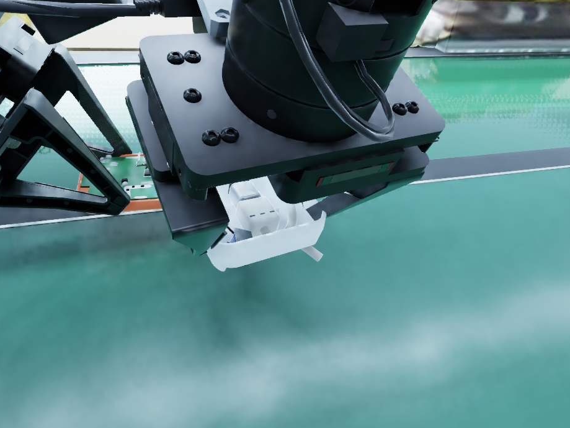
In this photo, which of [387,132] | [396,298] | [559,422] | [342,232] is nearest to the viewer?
[387,132]

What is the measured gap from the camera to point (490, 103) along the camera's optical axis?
0.55 m

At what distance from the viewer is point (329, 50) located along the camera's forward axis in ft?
0.34

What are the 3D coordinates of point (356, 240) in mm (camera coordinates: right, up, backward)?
(50, -18, -299)

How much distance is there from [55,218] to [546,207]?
383mm

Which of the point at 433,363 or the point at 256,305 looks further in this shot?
the point at 256,305

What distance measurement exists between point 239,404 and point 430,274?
0.491 feet

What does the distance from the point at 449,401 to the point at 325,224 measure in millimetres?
142

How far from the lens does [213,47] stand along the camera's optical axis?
15.3 centimetres

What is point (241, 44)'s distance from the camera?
0.403 feet

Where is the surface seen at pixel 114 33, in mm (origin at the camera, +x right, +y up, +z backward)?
(-273, 289, -662)

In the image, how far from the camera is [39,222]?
0.939 ft

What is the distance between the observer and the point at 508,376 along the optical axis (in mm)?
221

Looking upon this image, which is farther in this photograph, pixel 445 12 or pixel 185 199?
pixel 445 12

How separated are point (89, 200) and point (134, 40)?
0.49 m

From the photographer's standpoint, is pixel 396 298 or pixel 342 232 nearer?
pixel 396 298

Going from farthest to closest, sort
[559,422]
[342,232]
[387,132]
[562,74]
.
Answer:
1. [562,74]
2. [342,232]
3. [559,422]
4. [387,132]

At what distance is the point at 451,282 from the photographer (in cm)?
27.3

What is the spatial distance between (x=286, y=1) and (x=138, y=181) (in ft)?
0.75

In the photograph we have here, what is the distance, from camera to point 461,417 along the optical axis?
20.1 cm

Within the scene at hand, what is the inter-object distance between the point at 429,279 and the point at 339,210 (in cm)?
10.0

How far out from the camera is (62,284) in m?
0.24

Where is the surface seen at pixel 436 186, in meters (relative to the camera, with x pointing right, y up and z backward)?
(0.131, 0.024, -0.365)
